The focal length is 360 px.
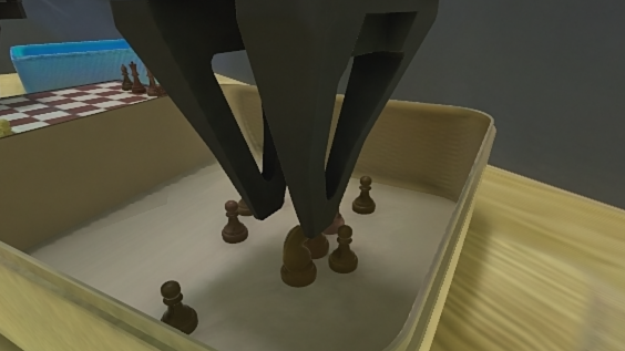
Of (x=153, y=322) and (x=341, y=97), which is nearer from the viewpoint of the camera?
(x=153, y=322)

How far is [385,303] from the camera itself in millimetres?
134

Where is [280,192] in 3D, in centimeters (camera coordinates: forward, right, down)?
(14.3, -1.2, 0.8)

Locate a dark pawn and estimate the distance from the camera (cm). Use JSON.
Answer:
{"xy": [186, 316], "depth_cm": 12.0}

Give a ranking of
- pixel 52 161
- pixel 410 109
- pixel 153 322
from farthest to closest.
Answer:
pixel 410 109
pixel 52 161
pixel 153 322

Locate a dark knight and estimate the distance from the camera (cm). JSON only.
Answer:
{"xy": [294, 262], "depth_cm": 13.8}

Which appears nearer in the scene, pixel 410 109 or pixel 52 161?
pixel 52 161

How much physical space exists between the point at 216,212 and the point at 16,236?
0.094 meters

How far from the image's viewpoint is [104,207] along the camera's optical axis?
20.3cm

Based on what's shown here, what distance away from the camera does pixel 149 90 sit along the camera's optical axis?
0.399 m

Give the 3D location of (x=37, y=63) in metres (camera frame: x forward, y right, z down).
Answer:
(0.462, -0.341, -0.134)

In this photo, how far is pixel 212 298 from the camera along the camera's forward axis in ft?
0.449

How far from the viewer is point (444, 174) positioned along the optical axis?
210 mm

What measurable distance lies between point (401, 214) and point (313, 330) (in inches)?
3.77

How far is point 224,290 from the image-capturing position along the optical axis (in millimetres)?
141

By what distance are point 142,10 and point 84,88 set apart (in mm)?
435

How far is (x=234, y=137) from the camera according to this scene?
0.117 metres

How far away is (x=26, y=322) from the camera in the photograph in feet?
0.312

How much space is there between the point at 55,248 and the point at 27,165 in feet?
0.134
